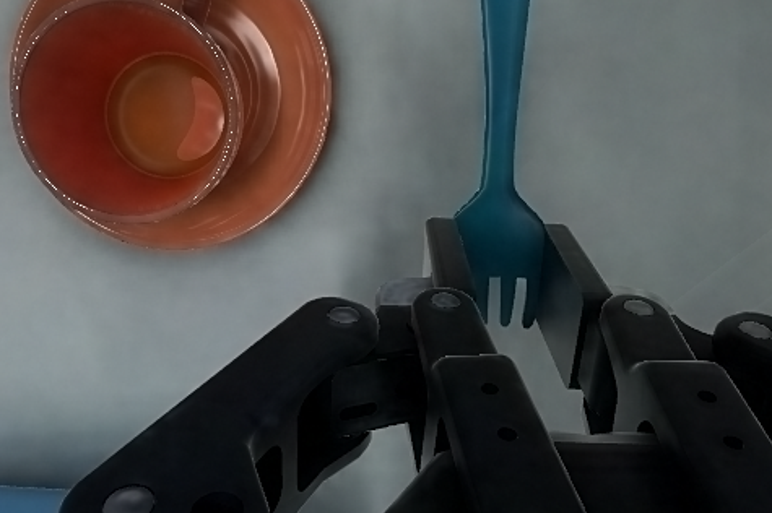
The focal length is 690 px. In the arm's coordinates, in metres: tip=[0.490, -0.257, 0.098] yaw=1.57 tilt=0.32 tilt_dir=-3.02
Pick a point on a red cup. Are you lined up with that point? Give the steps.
Red cup: pixel (93, 132)
Spot straight below the gripper: (464, 228)
Gap right in the image ≈ -0.115 m
Gap up in the image ≈ 0.027 m
Image right, in the arm's axes = (cos(yaw), sin(yaw)) = (cos(1.57), sin(1.57)) = (0.001, 1.000)
Image up, in the arm's axes = (-sin(yaw), cos(yaw)) = (-1.000, 0.001)
Move = gap right × image right + gap up × image up = -0.115 × (0.001, 1.000) + 0.027 × (-1.000, 0.001) = (-0.027, -0.115) m
New position = tip + move = (0.490, -0.257) + (-0.027, -0.115) = (0.463, -0.372) m
Distance to move = √((-0.027)² + (-0.115)²) = 0.118 m
Lined up (within 0.02 m)? 0.118 ≥ 0.02, so no
